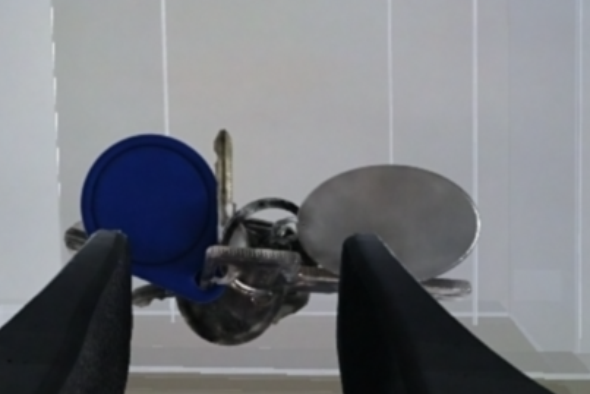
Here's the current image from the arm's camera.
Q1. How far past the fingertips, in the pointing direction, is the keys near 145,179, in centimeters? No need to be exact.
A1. About 4 centimeters.

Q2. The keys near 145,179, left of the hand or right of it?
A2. Left.

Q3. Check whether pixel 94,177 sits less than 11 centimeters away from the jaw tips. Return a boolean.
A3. True

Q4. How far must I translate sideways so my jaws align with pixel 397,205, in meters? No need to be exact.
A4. 0.04 meters right.

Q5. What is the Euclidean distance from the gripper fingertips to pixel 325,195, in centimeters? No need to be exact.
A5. About 4 centimeters.

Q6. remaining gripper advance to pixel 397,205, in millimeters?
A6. About 40 millimeters.

